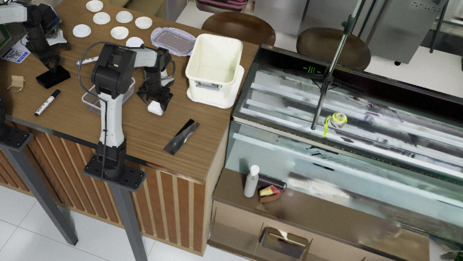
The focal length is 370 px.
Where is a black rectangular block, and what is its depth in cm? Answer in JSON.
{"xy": [58, 78], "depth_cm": 152.8}
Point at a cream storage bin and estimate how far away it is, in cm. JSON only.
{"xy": [207, 81], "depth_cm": 141.4}
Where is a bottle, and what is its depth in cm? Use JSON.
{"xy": [251, 188], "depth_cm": 162.6}
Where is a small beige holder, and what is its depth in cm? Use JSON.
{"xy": [15, 83], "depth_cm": 150.8}
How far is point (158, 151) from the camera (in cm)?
138.5
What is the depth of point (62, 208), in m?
2.319
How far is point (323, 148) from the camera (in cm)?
147.4
